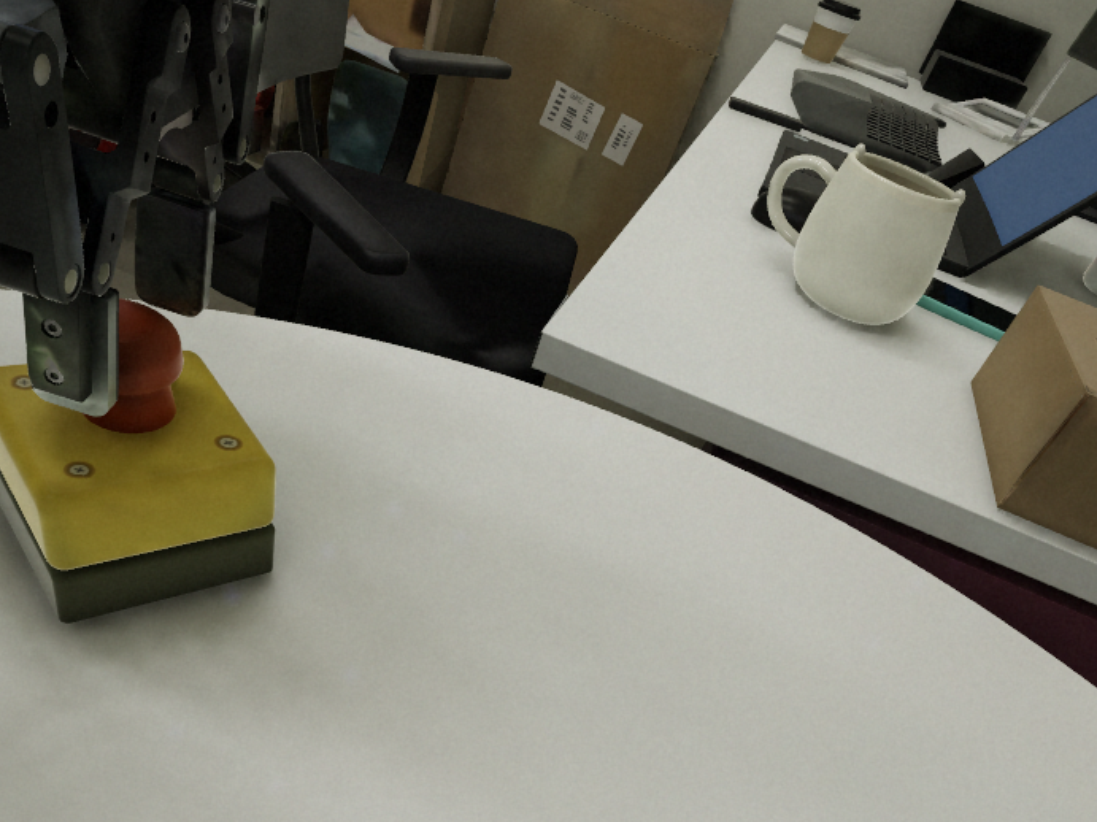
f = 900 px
- ok so the cream mug located at [862, 253] and the white stand located at [994, 122], which one is further away from the camera in this shot
= white stand
- For a two-finger grasp, how wide is the cream mug located at [862, 253] (millimeters)? Digits only.
= 148
